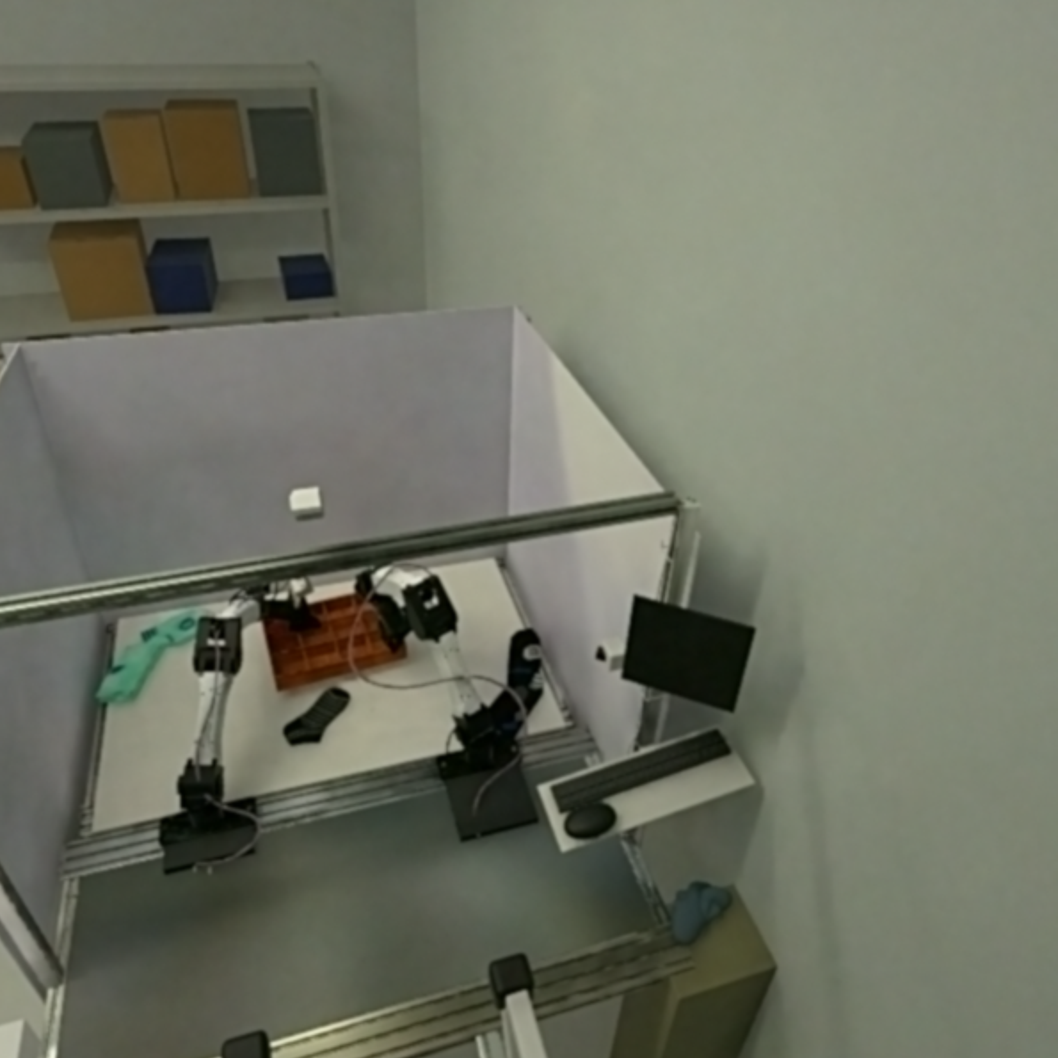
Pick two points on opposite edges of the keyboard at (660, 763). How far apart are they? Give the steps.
Physical span ≈ 35.1 cm
Opposite edges: (555, 800), (725, 741)
Span in the image = √((725 - 555)² + (800 - 741)²) = 180 px
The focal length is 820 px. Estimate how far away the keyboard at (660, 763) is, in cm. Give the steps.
Distance = focal length · physical span / span in the image = 820 · 35.1 / 180 = 159.9 cm
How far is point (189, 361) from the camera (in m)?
2.004
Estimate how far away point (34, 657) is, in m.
1.756
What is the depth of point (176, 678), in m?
2.170
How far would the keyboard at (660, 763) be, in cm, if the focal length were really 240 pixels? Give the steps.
Distance = focal length · physical span / span in the image = 240 · 35.1 / 180 = 46.8 cm
